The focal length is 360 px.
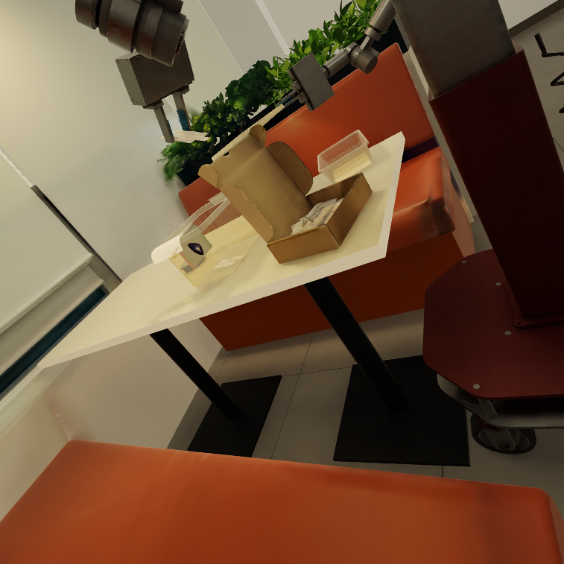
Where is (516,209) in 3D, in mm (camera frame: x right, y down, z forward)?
(427, -136, 702)

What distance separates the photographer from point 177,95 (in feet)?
2.393

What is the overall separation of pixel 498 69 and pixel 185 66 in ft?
1.833

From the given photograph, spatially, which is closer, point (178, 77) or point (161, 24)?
point (161, 24)

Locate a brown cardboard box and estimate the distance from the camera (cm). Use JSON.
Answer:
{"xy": [269, 194], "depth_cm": 76.0}

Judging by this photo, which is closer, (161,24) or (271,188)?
(161,24)

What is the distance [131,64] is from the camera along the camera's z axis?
1.986 feet

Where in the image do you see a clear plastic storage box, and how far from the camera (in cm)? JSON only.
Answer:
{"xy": [210, 240], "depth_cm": 81.1}

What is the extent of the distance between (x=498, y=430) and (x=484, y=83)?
729 millimetres

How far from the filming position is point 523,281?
0.787 m

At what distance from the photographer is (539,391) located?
28.31 inches

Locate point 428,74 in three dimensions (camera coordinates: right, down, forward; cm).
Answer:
(24.1, -35.0, 61.5)

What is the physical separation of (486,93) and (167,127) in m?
0.585

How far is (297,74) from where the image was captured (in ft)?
3.594

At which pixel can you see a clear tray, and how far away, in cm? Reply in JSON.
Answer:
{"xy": [333, 159], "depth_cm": 106.4}

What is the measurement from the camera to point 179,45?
0.436 m

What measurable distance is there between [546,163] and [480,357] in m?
0.415

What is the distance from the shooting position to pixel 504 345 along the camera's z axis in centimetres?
83.4

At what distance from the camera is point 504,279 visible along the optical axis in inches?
38.73

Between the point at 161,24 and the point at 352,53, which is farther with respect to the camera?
the point at 352,53
